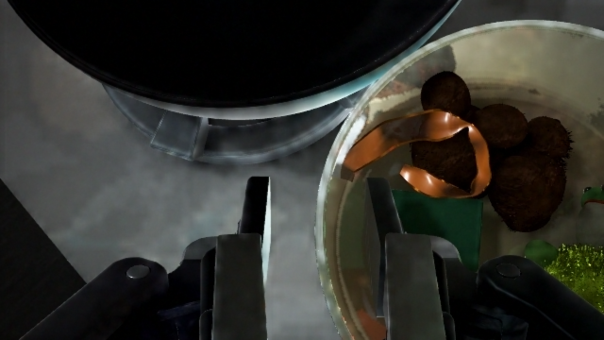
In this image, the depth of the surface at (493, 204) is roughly 21.4 centimeters.
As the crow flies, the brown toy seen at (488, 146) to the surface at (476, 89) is 3.5 centimeters.
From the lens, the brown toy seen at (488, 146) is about 20.3 centimeters away.
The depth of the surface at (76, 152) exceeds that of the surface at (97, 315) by 15.6 centimeters.
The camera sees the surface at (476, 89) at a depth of 22.9 centimeters.
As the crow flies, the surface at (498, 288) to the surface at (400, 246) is 2.2 centimeters.
